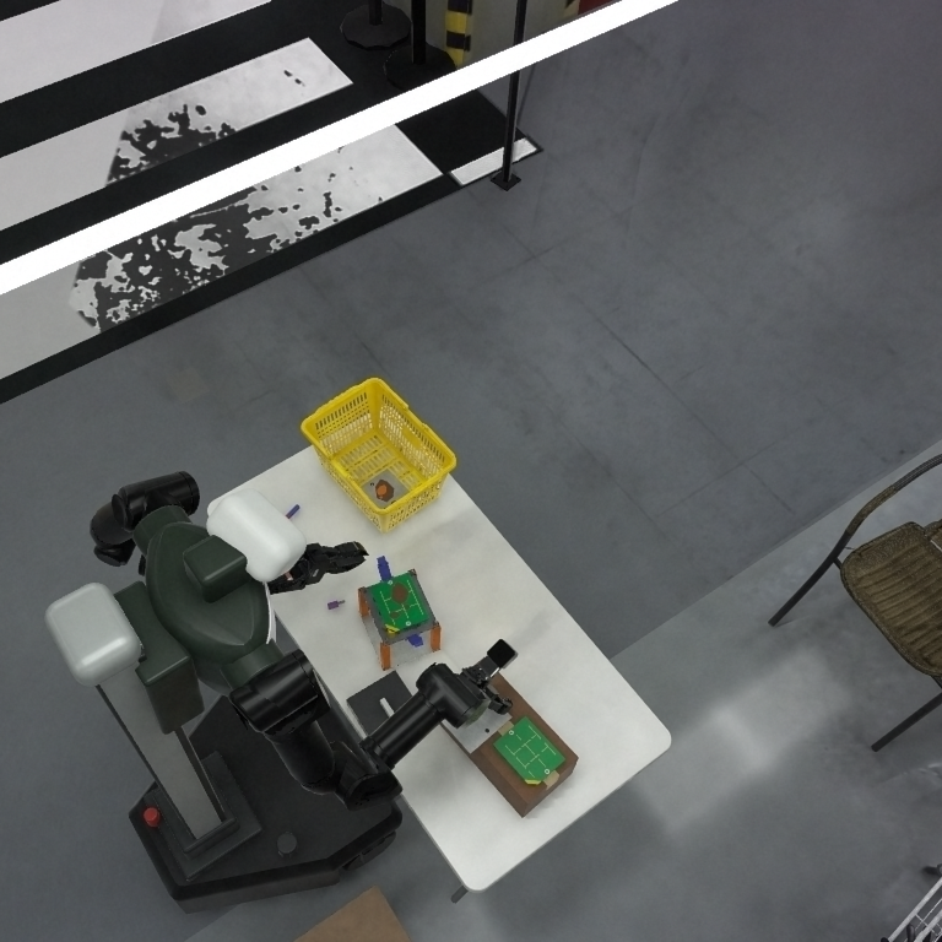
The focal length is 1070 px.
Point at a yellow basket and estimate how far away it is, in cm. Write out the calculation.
Position in the image: (377, 386)
Edges: (333, 399), (427, 503)
Span in pixels = sqrt((427 - 333)**2 + (503 - 399)**2) = 140 px
Real span ~ 36.5 cm
Distance from the camera = focal length * real span / span in pixels = 1070 * 36.5 / 140 = 279.0 cm
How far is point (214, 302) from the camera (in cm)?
408.1
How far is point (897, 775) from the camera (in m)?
3.136
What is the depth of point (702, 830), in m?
3.043
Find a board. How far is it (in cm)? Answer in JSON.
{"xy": [405, 599], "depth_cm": 250.6}
